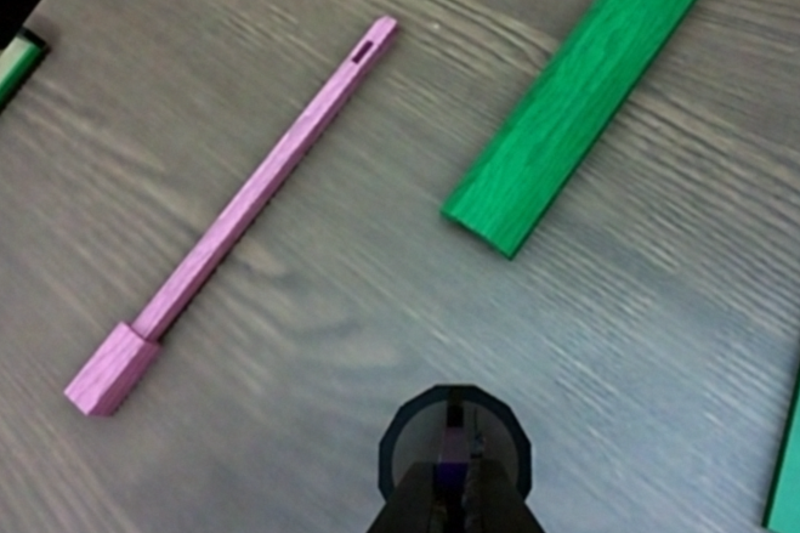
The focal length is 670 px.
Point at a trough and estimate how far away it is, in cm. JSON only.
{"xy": [522, 194], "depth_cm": 27.7}
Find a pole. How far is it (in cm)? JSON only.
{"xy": [134, 358], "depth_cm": 29.1}
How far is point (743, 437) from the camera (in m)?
0.242
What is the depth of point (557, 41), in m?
0.320
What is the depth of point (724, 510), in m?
0.235
